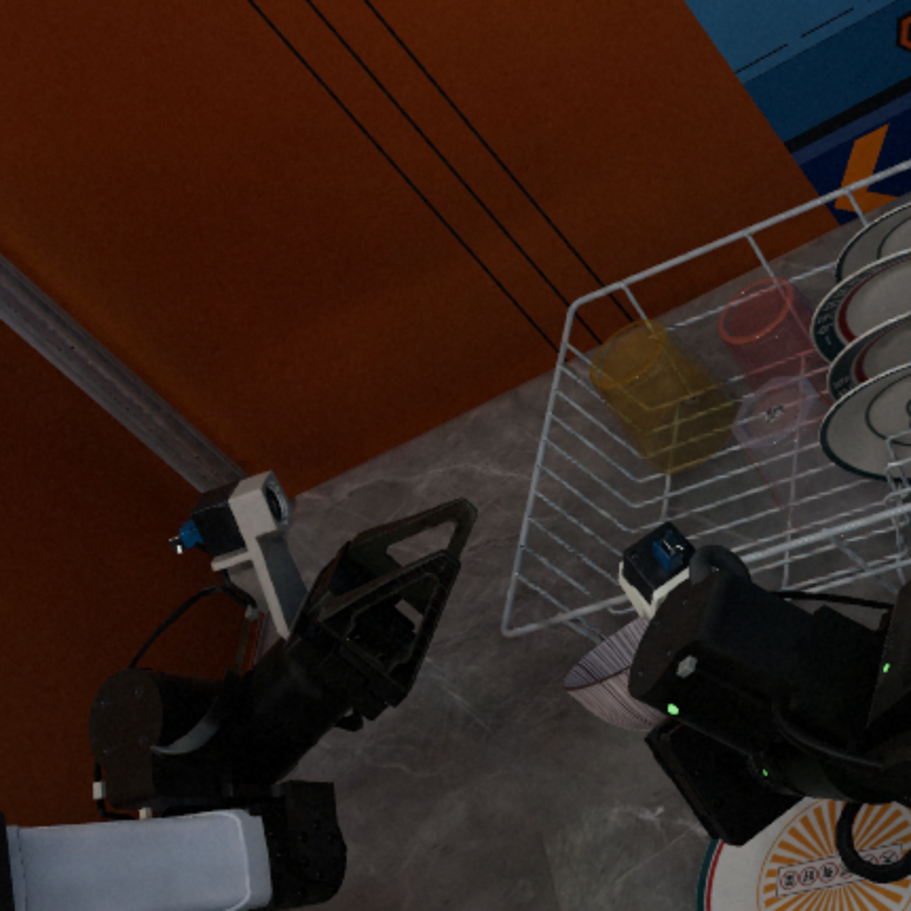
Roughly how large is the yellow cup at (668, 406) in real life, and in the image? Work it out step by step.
Real span ≈ 11.6 cm
Edges: (604, 342), (716, 454)
Apparent span = √((716 - 604)² + (454 - 342)²) = 158 px
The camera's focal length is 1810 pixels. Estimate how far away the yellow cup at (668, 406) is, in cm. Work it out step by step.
Distance from the camera = focal length × real span / apparent span = 1810 × 11.6 / 158 = 132.9 cm
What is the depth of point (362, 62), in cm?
140.2
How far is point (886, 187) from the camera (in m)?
1.473
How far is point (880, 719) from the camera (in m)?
0.710
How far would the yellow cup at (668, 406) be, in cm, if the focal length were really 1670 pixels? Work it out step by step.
Distance from the camera = focal length × real span / apparent span = 1670 × 11.6 / 158 = 122.6 cm
